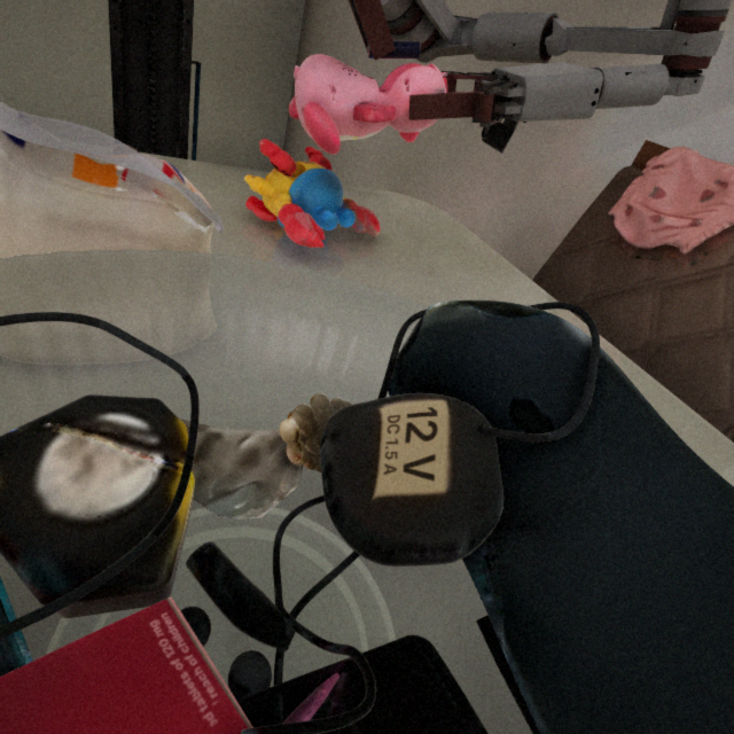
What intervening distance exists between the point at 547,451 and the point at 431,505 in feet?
0.247

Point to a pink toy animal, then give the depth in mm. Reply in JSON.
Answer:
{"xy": [356, 102], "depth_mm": 444}

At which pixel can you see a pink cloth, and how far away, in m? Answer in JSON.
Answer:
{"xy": [665, 190], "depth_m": 0.734}

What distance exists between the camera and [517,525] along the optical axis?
0.222 meters

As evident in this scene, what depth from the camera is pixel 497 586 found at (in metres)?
0.203

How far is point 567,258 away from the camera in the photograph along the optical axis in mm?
864

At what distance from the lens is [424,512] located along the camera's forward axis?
20.6cm

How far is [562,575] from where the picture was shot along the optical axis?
0.203 metres

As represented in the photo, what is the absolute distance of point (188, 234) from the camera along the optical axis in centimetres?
28.7

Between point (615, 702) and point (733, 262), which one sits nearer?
point (615, 702)

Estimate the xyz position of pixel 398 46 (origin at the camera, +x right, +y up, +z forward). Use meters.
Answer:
(0.030, 0.302, 0.444)

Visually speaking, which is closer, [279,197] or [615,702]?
[615,702]

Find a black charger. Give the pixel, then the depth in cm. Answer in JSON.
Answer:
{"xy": [427, 447], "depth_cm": 22.3}

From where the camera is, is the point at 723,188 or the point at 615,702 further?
the point at 723,188

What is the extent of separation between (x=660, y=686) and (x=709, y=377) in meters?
0.612

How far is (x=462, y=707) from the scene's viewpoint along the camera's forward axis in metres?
0.177

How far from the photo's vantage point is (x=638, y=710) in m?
0.160

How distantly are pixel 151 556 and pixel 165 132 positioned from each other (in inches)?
42.00

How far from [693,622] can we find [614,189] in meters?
0.822

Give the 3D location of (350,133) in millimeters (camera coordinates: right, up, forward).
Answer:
(-16, 231, 467)
